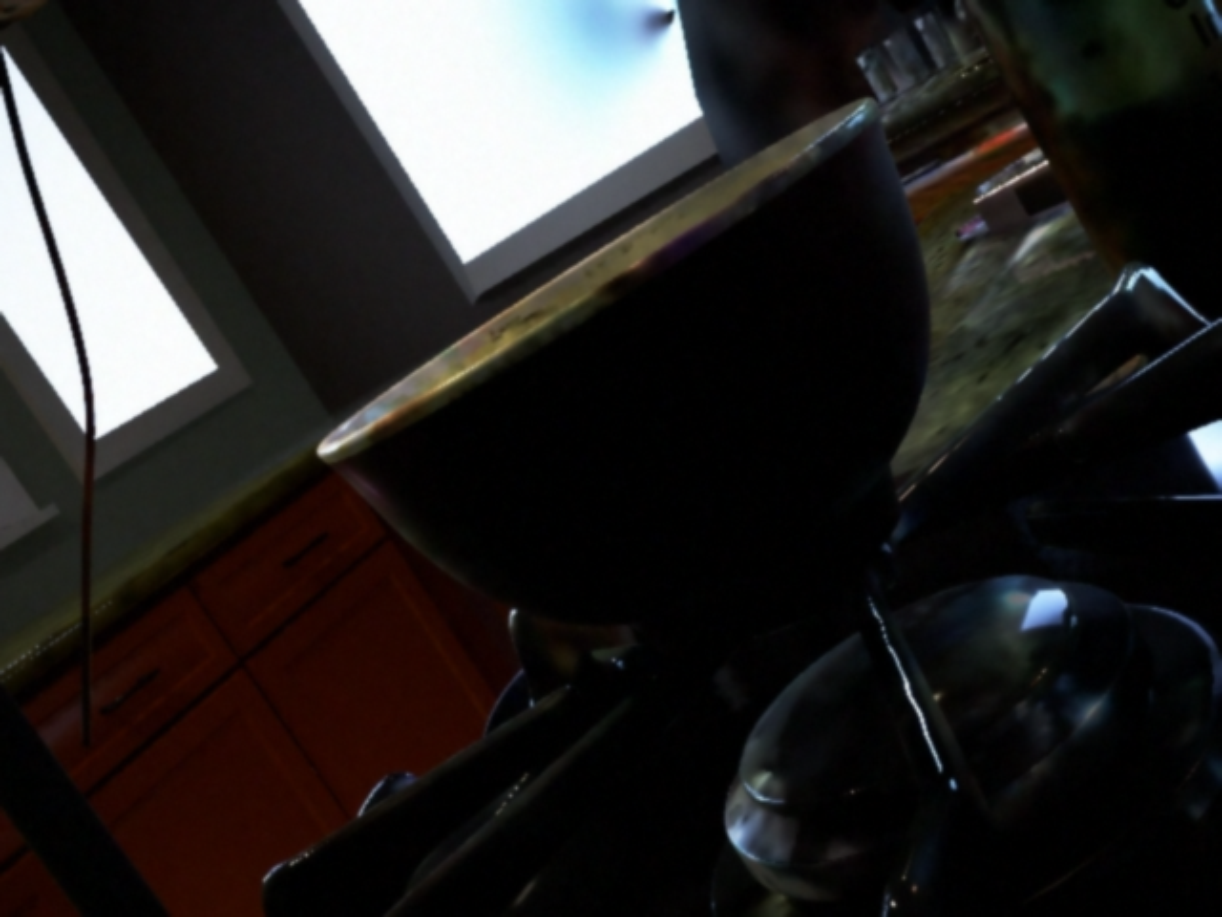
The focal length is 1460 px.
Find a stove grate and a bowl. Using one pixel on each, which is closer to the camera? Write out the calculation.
Stove grate: pixel (1049, 451), depth ≈ 34.1 cm
Bowl: pixel (543, 453), depth ≈ 21.2 cm
Depths: 21.2 < 34.1
Closer: bowl
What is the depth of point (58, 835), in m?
0.675
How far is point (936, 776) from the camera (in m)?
0.166
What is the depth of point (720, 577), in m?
0.231
